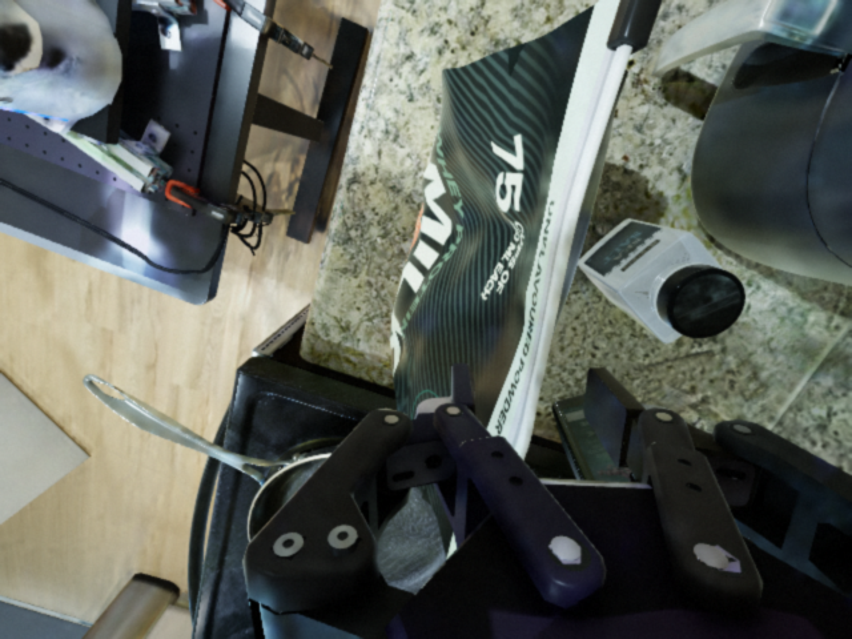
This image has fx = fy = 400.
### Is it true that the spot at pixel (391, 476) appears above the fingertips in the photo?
No.

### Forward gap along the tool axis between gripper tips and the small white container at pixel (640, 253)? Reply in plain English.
That'd be 20.7 centimeters.

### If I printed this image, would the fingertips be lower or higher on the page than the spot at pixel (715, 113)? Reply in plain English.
The fingertips are lower in the image.

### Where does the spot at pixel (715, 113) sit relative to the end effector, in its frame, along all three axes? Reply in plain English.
It needs 20.2 centimeters right, 14.7 centimeters up and 25.2 centimeters forward.

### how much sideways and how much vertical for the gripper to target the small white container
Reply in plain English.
13.5 centimeters right and 2.9 centimeters up.

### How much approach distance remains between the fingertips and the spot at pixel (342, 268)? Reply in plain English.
Roughly 31.7 centimeters.

